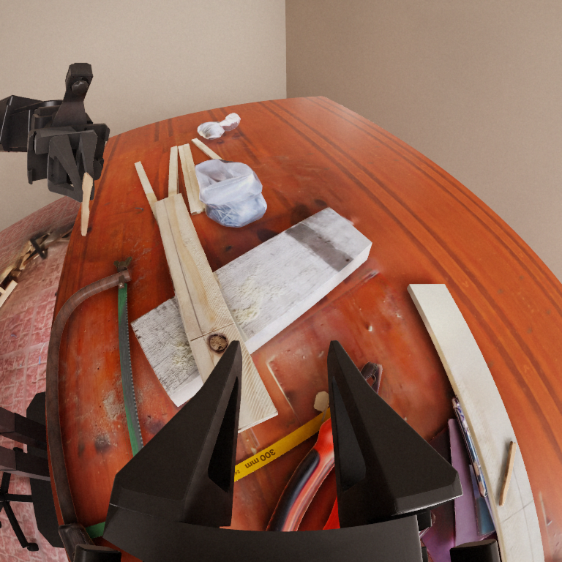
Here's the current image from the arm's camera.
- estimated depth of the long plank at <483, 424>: 0.203 meters
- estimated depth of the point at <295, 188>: 0.474 meters
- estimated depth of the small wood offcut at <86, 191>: 0.215 meters
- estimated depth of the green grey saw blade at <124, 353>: 0.265 meters
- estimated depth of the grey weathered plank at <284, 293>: 0.291 meters
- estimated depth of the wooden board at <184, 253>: 0.330 meters
